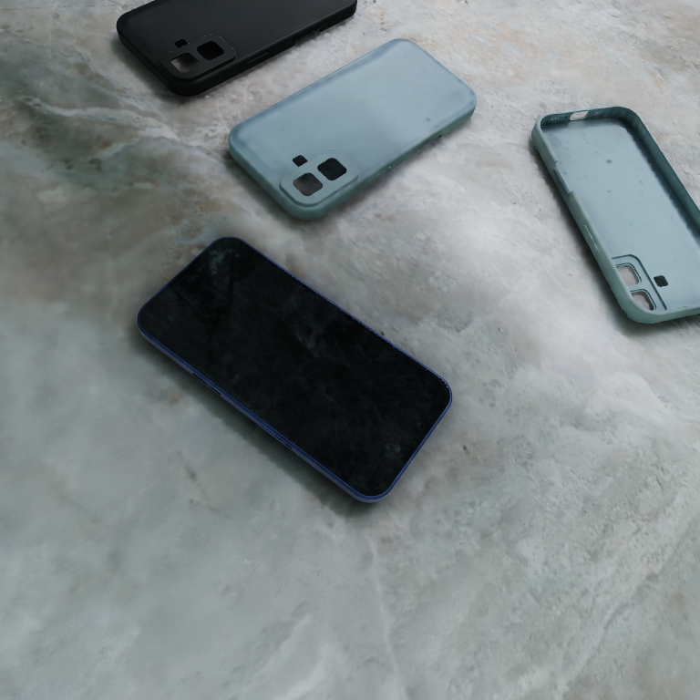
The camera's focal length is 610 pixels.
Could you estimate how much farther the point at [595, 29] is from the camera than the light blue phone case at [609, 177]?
64 mm
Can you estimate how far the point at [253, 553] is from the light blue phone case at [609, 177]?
300 mm
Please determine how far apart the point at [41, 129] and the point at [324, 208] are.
167 mm
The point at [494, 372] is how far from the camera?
307 mm
